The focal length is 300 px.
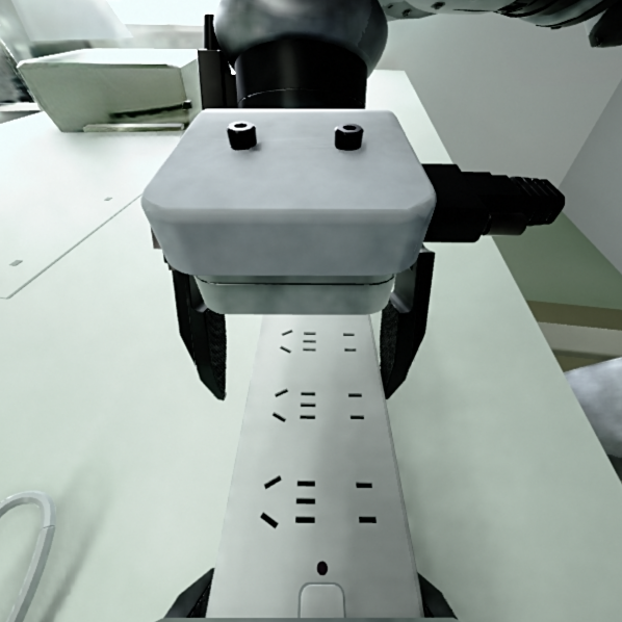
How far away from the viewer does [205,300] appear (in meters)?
0.063

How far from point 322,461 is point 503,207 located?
11.2 cm

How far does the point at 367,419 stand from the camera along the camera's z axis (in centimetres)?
14.0

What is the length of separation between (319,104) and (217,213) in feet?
0.244

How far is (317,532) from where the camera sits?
10.9 centimetres

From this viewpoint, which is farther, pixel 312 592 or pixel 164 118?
pixel 164 118

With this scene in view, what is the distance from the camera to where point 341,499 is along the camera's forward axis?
117 mm

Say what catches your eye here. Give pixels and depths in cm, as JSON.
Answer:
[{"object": "white box", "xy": [154, 91], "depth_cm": 67.3}, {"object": "white cord", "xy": [24, 592], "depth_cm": 14.2}]

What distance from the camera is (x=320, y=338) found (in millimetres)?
175

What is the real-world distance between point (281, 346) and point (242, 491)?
0.240ft

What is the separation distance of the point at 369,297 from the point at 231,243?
0.029 m

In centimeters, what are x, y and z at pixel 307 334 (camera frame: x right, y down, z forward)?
(-0.2, 1.4, 17.9)

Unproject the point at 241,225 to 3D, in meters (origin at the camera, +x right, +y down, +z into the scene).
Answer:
(-0.010, -0.013, 0.044)

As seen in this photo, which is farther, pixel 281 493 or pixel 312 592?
pixel 281 493

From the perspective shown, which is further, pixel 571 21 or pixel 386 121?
pixel 571 21

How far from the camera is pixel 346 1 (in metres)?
0.083

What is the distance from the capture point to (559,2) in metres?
0.126

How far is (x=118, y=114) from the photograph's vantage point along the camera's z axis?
2.306 feet
